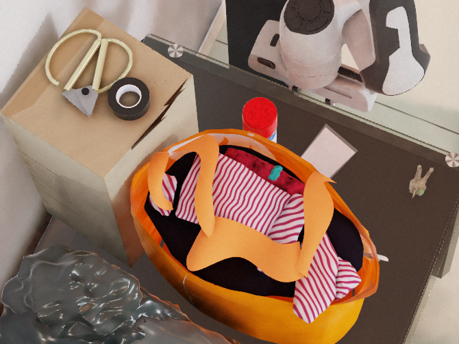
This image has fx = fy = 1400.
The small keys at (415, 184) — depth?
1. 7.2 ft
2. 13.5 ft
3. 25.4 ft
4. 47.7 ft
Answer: 1
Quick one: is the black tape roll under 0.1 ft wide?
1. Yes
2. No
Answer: 2
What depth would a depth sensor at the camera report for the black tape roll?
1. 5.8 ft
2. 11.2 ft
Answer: 1
